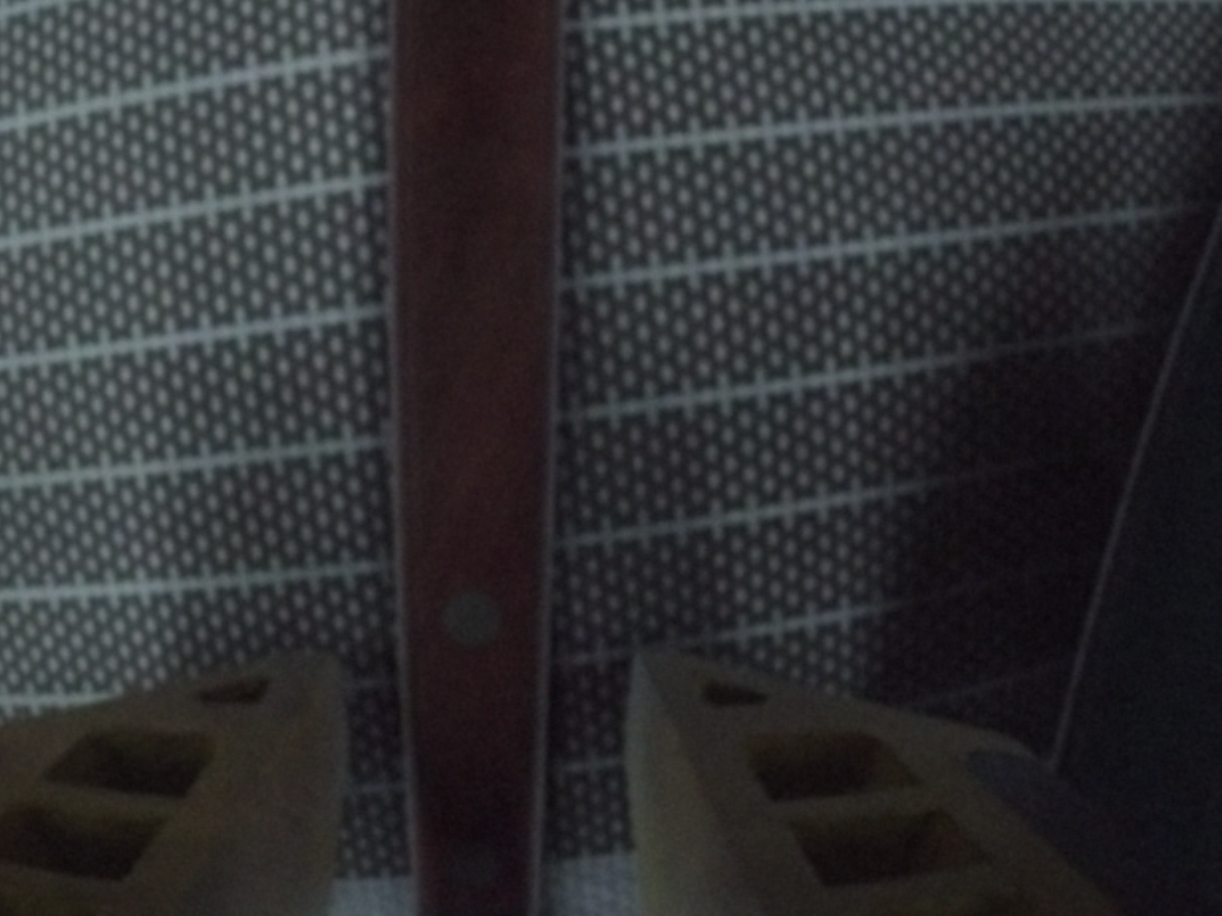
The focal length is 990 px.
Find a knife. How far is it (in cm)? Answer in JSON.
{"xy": [493, 595], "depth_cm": 8.7}
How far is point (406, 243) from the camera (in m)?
0.085
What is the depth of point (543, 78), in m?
0.085
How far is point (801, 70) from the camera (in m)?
0.095
